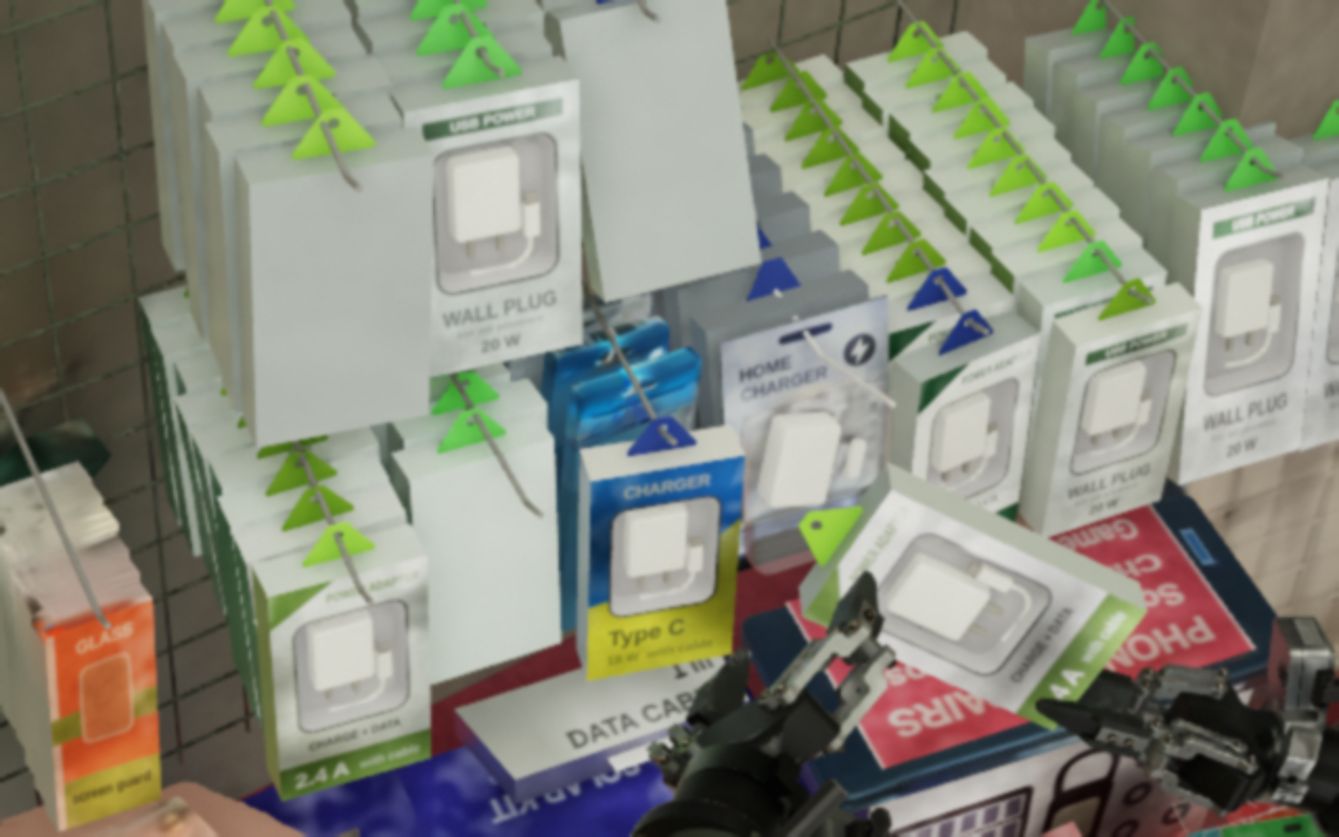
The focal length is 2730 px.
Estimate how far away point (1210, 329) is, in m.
1.75
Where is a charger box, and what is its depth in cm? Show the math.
Position in the image: (971, 620)
Edges: (923, 671), (998, 514)
Size in pixels = sqrt((998 - 923)^2 + (671 - 514)^2) = 174 px
Physical size ≈ 9.6 cm
Distance from the camera = focal length * physical size / size in pixels = 2730 * 9.6 / 174 = 150.6 cm
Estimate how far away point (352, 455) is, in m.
1.52
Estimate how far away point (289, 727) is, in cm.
150.5
